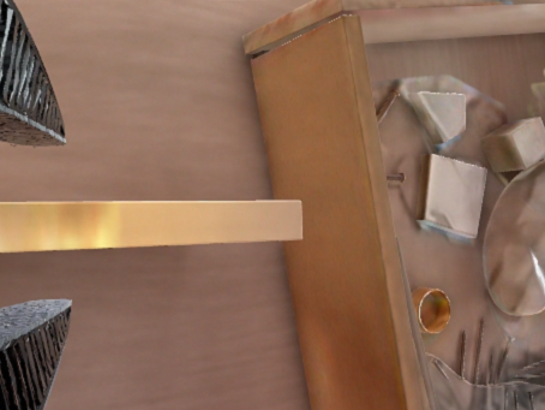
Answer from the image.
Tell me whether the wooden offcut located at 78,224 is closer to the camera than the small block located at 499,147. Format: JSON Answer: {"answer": true}
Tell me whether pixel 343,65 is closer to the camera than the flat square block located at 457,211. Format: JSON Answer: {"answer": true}
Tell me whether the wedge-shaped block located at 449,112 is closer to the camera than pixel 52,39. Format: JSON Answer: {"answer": false}
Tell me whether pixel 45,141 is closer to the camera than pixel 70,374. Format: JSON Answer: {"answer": true}
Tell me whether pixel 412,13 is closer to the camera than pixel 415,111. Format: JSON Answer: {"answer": true}
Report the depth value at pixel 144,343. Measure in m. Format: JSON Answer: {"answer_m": 0.351}
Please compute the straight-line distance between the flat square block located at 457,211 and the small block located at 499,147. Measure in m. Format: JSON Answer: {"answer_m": 0.054}
